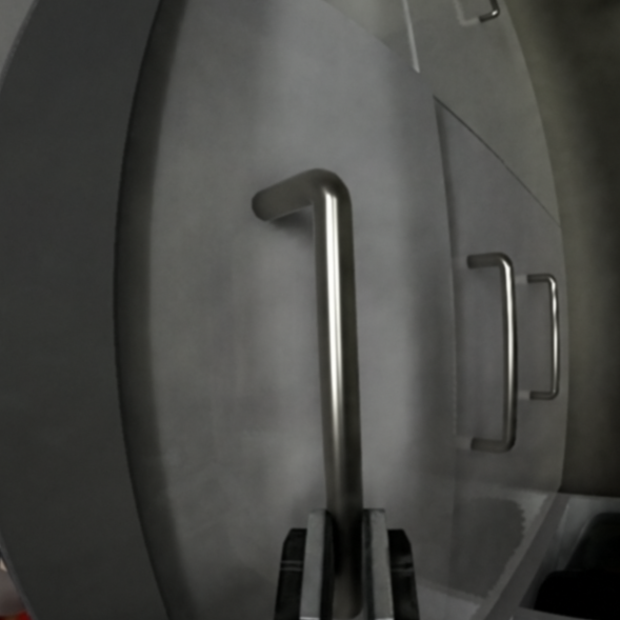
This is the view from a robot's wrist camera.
**Question:** Using depth, how far is point <348, 523> from the drawer seen at <441, 46>?
**Answer:** Measured in 3D, the distance from point <348, 523> to the drawer seen at <441, 46> is 367 mm.

**Question:** From where this photo was taken, how far away is point <348, 523>?
**Answer:** From the viewpoint of this photo, point <348, 523> is 94 mm away.

**Question:** How far away does point <463, 75> sit from the point where this was shot?
**Answer:** The distance between the lens and point <463, 75> is 303 mm.

**Question:** How far is point <427, 234> located from point <388, 522>?
**Answer:** In the real scene, point <427, 234> and point <388, 522> are separated by 157 mm, point to point.

